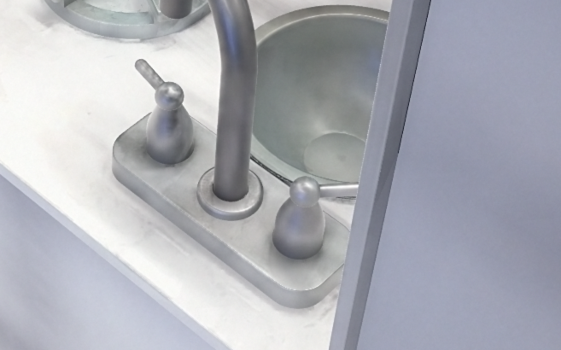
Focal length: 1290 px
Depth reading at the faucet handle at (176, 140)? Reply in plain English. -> Looking through the camera, the faucet handle at (176, 140) is about 73.9cm away.
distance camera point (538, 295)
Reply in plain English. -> Along the camera's viewing axis, point (538, 295) is 51.1cm out.
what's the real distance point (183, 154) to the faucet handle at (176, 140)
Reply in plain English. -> Straight-line distance, point (183, 154) to the faucet handle at (176, 140): 1.5cm.
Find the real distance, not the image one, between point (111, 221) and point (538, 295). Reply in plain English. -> In the real scene, point (111, 221) and point (538, 295) are separated by 30.5cm, point to point.
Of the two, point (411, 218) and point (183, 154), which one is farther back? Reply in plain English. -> Of point (411, 218) and point (183, 154), the more remote from the camera is point (183, 154).
